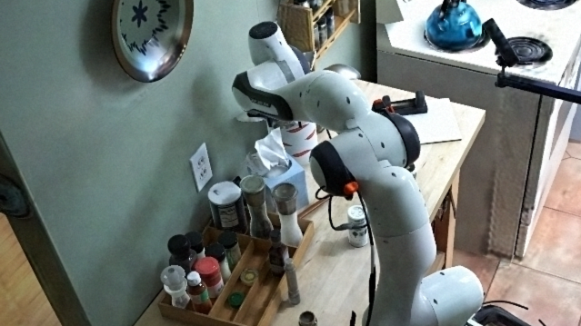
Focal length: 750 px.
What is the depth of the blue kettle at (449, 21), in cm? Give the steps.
Actual size ≈ 18.4 cm
Edges: (426, 21), (480, 21)
Size in pixels = 480 − 426 = 54 px
Depth = focal length × actual size / size in pixels = 750 × 18.4 / 54 = 255.6 cm
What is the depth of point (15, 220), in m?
1.479
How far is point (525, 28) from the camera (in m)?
2.649
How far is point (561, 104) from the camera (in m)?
2.717
